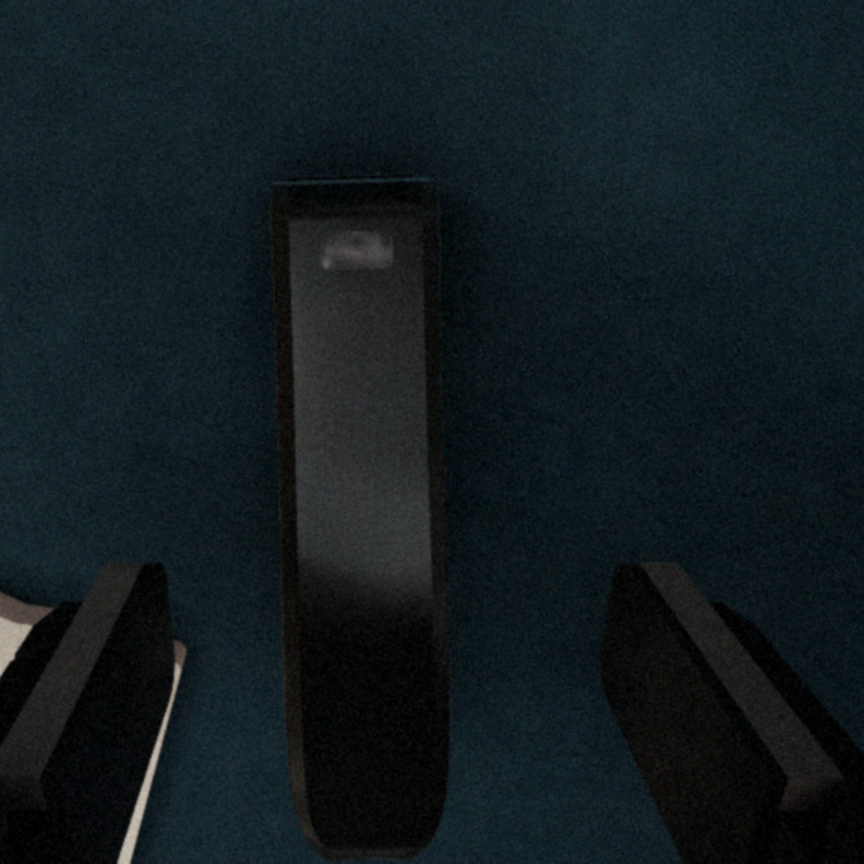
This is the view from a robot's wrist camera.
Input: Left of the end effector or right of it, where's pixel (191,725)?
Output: Should be left.
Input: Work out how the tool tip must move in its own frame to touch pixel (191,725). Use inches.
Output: The gripper should go 1.9 in to the left, 3.3 in down and 2.6 in forward.
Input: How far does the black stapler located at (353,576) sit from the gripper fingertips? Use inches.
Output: roughly 0.6 in
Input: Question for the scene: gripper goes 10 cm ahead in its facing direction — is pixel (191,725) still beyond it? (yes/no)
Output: No.
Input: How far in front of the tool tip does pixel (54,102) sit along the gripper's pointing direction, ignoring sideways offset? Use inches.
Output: Around 2.5 in forward.
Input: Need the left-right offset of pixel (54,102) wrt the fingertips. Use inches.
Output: Maybe 2.4 in to the left.
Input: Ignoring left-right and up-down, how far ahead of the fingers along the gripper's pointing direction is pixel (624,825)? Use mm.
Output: Still 68 mm.
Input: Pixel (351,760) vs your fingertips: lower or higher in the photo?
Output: In the photo, pixel (351,760) appears lower than the fingertips.
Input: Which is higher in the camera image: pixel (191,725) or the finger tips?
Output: In the camera image, the finger tips appear higher than pixel (191,725).
